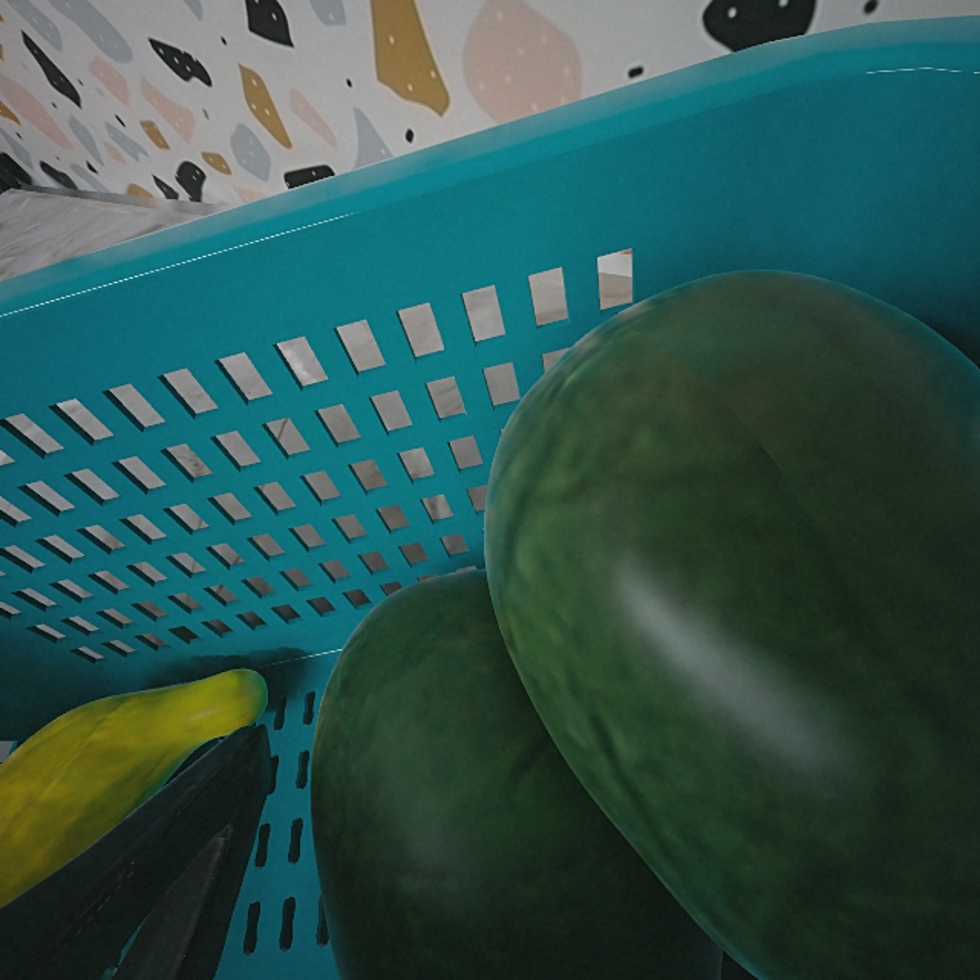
**Distance of the surface at column 146, row 333 from the lens?**
7.1 cm.

**Quick one: in the hand's frame, is the surface at column 101, row 512 up or down from the tool line, and how far?**
Up: 4.4 cm.

**How big is the gap between the gripper tips and the surface at column 570, row 244?**
9.4 cm.

**Is the surface at column 101, row 512 left or right of the gripper, and by how much?**
Left: 7.9 cm.

